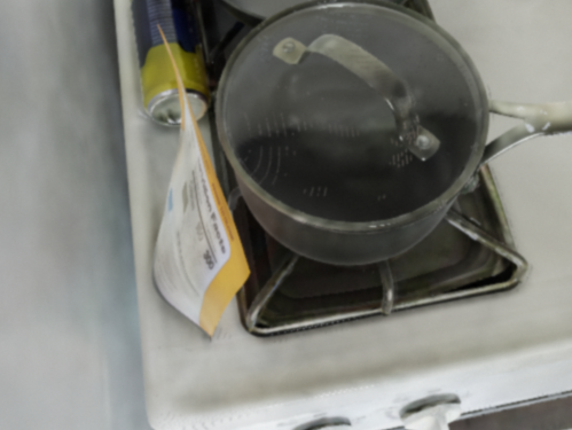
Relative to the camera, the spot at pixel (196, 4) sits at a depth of 55.0 cm.
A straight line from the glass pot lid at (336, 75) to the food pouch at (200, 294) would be 15.5 cm long.
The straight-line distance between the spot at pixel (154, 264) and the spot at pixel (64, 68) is 17.9 cm.
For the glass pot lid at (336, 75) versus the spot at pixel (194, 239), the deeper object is the glass pot lid at (336, 75).
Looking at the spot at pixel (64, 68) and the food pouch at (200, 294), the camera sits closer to the food pouch at (200, 294).
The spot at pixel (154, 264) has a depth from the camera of 41.3 cm.
